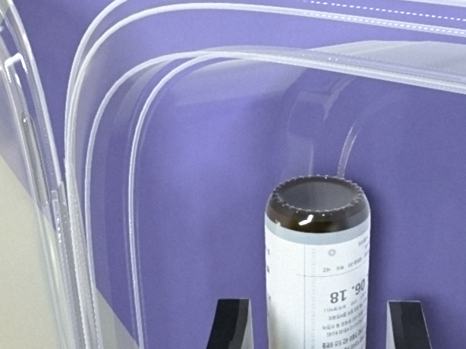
Looking at the gripper, is point column 73, row 35 off to its left or its right?
=> Left
Distance from the jaw tips to point column 73, row 35 along the approach axis? No need to be exact.
=> 0.07 m
Using the camera on the wrist, should the hand be nudged up or down to point right at point column 73, row 35?
=> Up
